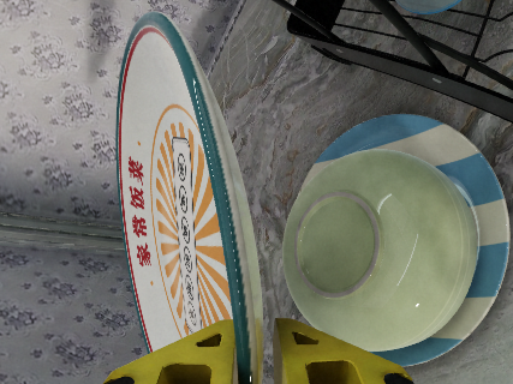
What is the fingertip distance to the light green bowl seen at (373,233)?
~14.6 cm.
